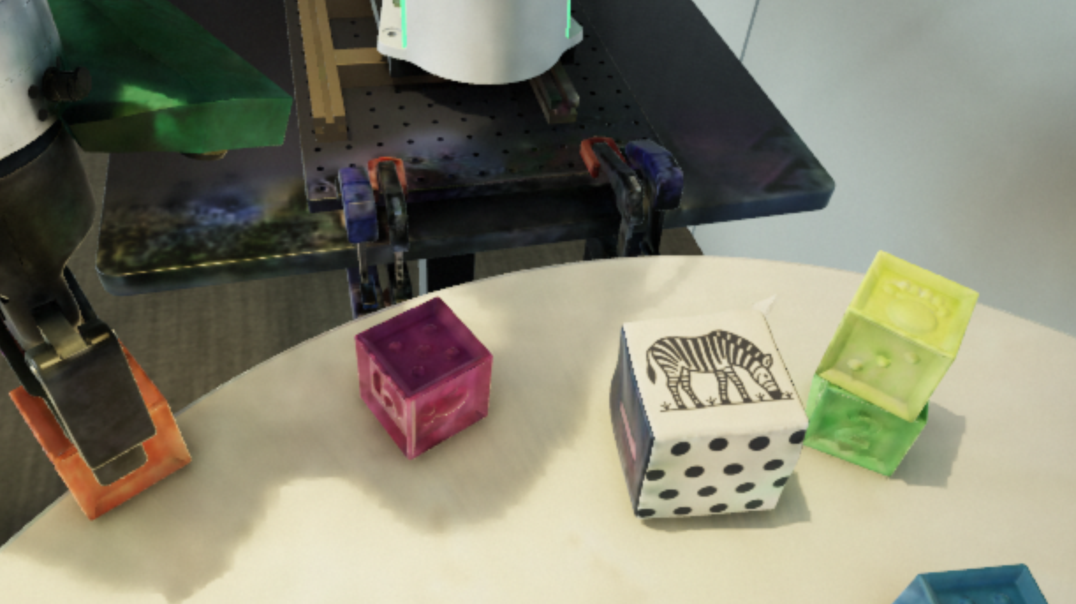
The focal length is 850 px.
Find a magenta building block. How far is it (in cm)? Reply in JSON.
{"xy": [412, 393], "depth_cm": 42.9}
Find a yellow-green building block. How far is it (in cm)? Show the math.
Location: (895, 358)
Endpoints: (867, 401), (931, 273)
Apparent size = sqrt((931 - 867)^2 + (401 - 273)^2) = 143 px
Real size: about 7.5 cm
Distance = focal length * real size / apparent size = 850 * 7.5 / 143 = 44.6 cm
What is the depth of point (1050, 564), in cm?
45.1
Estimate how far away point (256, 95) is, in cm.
31.1
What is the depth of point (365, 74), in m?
0.755
